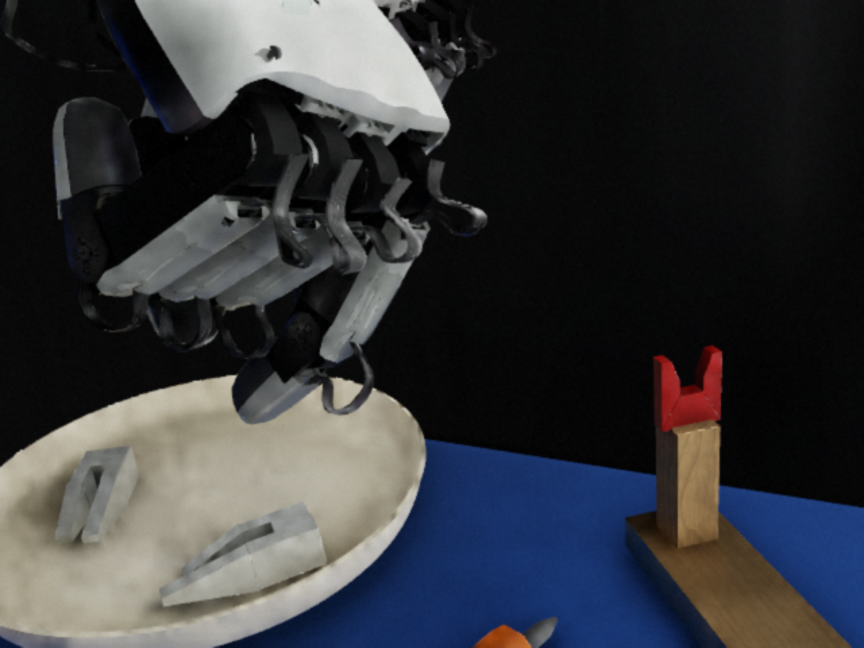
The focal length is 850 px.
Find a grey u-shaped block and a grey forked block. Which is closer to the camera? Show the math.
Grey u-shaped block: at (104, 470), depth ≈ 38.2 cm
Grey forked block: at (240, 560), depth ≈ 31.4 cm
Comparison: 31.4 < 38.2
Closer: grey forked block
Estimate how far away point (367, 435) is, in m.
0.415
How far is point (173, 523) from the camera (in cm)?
37.0
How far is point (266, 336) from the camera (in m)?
0.251
